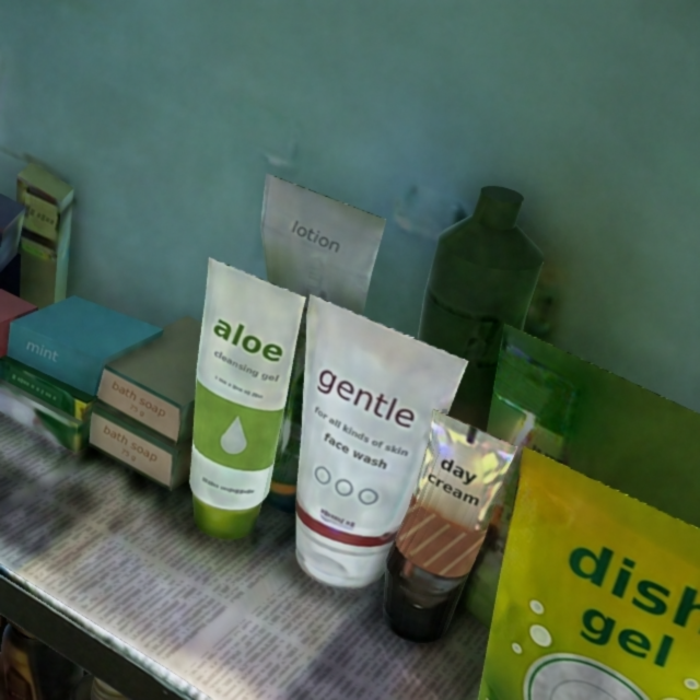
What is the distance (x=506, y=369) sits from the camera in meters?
0.48

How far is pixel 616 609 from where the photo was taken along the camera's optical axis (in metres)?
0.41

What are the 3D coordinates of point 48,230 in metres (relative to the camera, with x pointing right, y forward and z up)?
(-0.181, 0.672, 0.072)

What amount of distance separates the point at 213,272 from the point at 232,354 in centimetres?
3.9

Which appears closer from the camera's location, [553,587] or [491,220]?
[553,587]

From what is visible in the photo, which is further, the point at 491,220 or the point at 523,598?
the point at 491,220

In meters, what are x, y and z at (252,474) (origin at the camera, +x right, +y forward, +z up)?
(-0.047, 0.530, -0.059)

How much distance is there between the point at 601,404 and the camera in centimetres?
46.3

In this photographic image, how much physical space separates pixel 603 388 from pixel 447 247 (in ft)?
0.31

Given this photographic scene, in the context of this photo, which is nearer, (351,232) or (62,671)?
(351,232)

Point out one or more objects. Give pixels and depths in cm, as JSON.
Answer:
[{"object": "teal box", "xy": [82, 340], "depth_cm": 58.6}, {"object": "green soap packet", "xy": [30, 380], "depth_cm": 59.7}]

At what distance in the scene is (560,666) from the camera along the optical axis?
16.90 inches

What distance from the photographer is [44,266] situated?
2.245 feet

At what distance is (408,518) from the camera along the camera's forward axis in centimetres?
49.7

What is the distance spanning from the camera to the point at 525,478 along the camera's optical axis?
41.7 centimetres

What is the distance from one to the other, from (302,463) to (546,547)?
0.469ft

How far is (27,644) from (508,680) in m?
0.40

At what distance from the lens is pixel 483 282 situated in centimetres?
49.0
